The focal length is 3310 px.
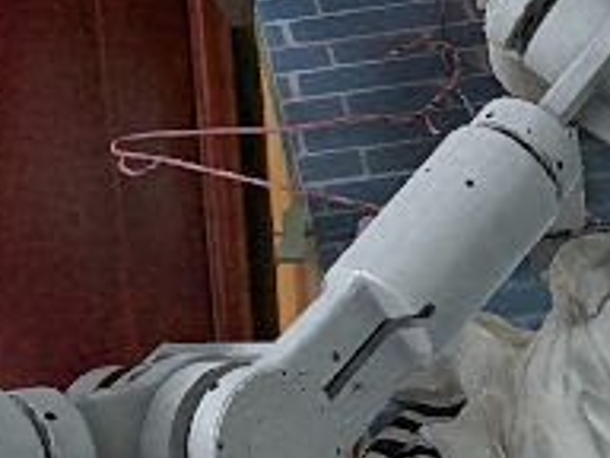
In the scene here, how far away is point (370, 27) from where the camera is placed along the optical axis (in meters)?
2.570

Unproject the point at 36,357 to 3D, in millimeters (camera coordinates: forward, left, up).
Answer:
(2964, 239, -115)

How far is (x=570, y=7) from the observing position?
1.806 metres

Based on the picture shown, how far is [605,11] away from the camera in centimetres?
180.6

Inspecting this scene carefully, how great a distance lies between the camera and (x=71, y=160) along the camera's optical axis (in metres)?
2.850

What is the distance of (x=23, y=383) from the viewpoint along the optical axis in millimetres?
2978

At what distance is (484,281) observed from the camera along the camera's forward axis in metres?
1.727

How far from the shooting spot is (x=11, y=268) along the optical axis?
2.905 meters

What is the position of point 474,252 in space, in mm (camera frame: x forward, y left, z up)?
(1720, -88, -12)

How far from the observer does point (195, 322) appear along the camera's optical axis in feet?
9.737

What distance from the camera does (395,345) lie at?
1717 mm
